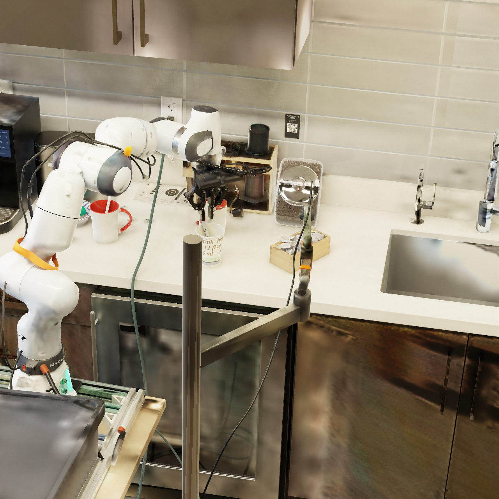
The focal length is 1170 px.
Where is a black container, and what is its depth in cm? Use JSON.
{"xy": [259, 134], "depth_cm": 370.8}
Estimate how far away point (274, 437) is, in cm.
361.5
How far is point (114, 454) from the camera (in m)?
2.90
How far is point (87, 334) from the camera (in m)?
3.62
